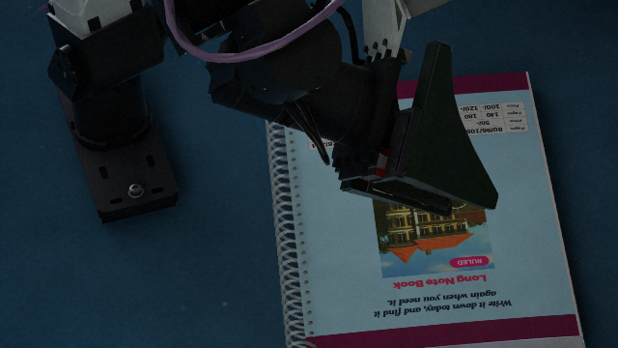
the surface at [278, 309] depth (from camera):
1.85 m
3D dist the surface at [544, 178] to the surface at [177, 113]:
0.33 m
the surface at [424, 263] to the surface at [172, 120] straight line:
0.29 m
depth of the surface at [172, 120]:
2.01 m
